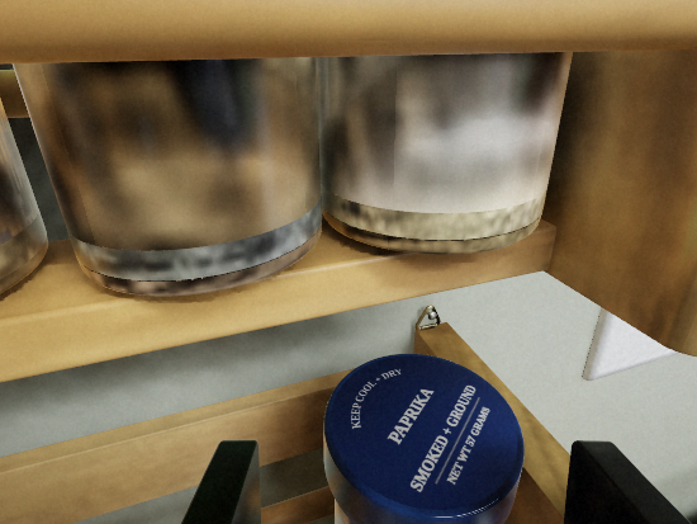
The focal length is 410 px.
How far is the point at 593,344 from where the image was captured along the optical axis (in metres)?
0.218

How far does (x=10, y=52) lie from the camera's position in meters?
0.031

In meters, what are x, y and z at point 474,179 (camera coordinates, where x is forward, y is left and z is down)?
(0.064, -0.020, -0.013)

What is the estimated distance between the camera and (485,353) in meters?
0.195

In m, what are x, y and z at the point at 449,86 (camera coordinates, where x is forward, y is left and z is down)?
(0.058, -0.014, -0.025)

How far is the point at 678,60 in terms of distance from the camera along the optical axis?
6.0cm

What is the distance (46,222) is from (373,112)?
0.098 m

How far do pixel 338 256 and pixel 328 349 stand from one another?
9.4 centimetres

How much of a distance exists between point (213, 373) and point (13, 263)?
0.311 ft

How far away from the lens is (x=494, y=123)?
0.061 metres

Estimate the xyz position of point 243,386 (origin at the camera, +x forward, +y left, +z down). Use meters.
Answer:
(0.156, 0.039, 0.046)

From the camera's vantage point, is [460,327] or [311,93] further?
[460,327]

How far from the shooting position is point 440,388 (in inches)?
4.60

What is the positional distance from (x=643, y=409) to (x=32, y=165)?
13.20 inches

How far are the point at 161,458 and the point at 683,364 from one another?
0.972ft

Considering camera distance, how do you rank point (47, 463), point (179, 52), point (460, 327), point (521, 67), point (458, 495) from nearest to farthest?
point (179, 52)
point (521, 67)
point (458, 495)
point (47, 463)
point (460, 327)

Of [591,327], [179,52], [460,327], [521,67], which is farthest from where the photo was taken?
[591,327]

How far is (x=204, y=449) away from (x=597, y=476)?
127 mm

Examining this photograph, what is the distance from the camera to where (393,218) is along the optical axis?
0.070 metres

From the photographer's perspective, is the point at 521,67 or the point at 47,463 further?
the point at 47,463

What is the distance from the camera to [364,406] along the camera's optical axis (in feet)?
0.366

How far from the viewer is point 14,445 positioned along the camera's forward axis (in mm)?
136

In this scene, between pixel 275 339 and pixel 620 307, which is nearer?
pixel 620 307
